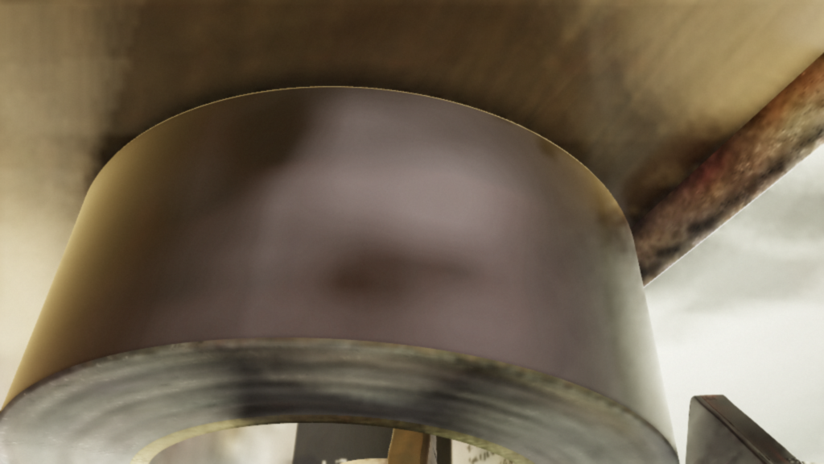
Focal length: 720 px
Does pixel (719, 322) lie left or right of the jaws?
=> right
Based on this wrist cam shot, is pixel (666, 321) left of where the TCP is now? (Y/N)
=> N
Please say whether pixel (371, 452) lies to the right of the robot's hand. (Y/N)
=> N
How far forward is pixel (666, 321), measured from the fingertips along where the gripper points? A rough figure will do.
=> 2 centimeters
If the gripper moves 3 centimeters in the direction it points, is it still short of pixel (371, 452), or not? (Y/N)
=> N
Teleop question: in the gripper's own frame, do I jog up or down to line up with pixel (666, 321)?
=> up
